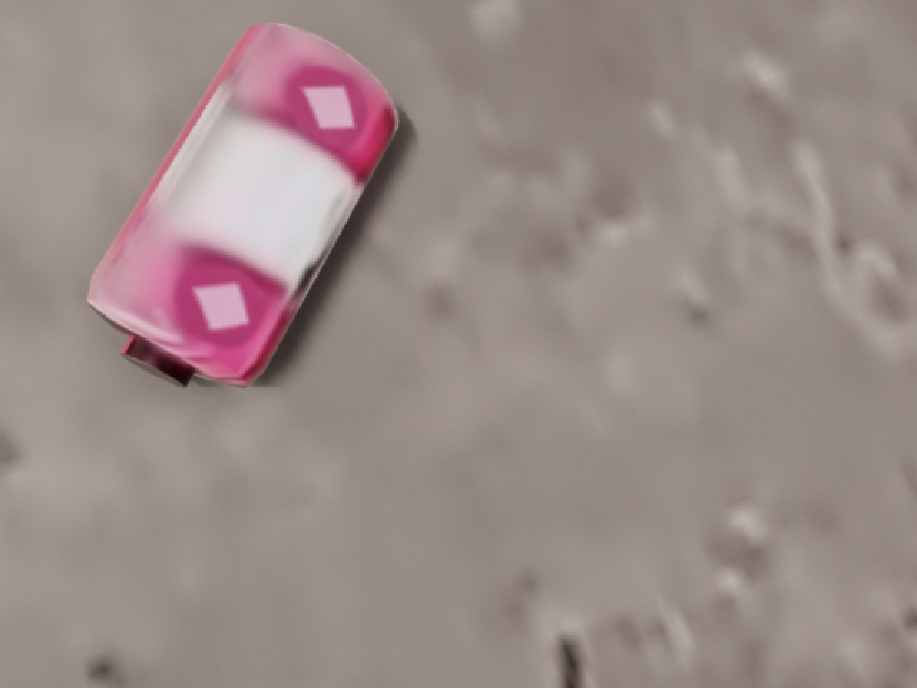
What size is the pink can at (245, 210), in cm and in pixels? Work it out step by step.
True size ≈ 11.3 cm
Edge pixels: (149, 372), (342, 50)
Apparent size = √((342 - 149)² + (372 - 50)²) = 375 px
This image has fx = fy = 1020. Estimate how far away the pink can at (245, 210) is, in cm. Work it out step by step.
Depth = focal length · true size / apparent size = 1020 · 11.3 / 375 = 30.7 cm
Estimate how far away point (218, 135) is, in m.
0.302
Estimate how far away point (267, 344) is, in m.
0.307
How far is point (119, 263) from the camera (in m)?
0.294
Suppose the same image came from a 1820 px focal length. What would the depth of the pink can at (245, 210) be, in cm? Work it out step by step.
Depth = focal length · true size / apparent size = 1820 · 11.3 / 375 = 54.8 cm
